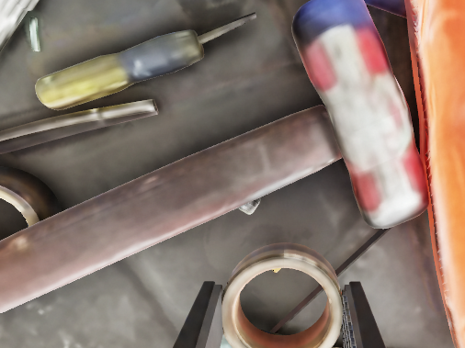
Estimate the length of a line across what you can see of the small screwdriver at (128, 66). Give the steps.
Physical size ≈ 8.0 cm
Endpoints: (37, 97), (216, 37)
Size in the image = sqrt((216 - 37)^2 + (97 - 37)^2) = 189 px
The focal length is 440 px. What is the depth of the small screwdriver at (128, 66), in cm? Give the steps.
Distance = focal length * physical size / size in the image = 440 * 8.0 / 189 = 18.6 cm
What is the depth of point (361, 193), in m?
0.187
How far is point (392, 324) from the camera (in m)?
0.234
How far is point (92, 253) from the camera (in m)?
0.188
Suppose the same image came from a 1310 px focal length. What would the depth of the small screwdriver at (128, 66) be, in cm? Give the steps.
Distance = focal length * physical size / size in the image = 1310 * 8.0 / 189 = 55.4 cm
